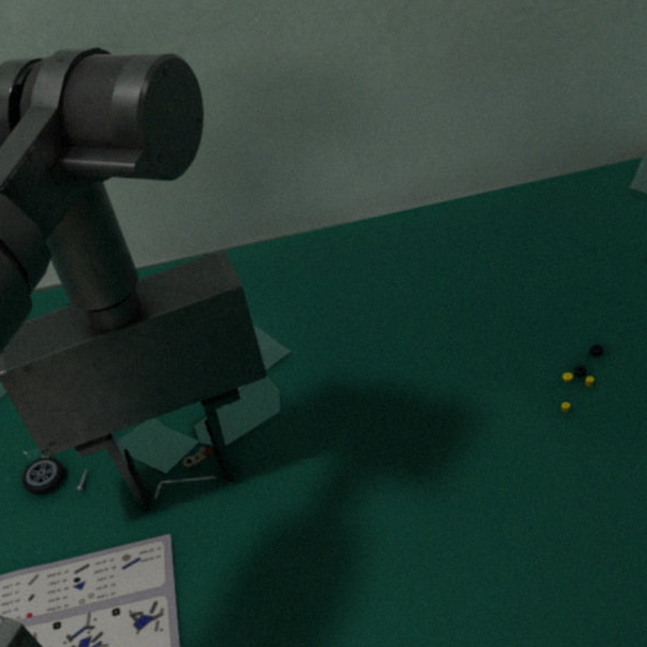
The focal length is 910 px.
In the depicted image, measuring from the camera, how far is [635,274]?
801mm

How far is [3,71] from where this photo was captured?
1.521 feet

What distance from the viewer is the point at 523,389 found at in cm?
72.5

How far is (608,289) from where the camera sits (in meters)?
0.79

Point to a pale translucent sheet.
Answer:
[158,444]

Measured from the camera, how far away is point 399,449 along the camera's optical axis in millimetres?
698

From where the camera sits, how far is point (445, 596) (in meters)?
0.60

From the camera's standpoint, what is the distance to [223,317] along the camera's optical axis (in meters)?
0.58

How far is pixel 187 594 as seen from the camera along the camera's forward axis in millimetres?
625

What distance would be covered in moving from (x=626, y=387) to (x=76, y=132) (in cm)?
45.7

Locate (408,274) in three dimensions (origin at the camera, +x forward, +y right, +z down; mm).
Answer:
(847, 73, -41)

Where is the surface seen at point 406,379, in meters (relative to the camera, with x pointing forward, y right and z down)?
(0.750, 0.064, 0.047)
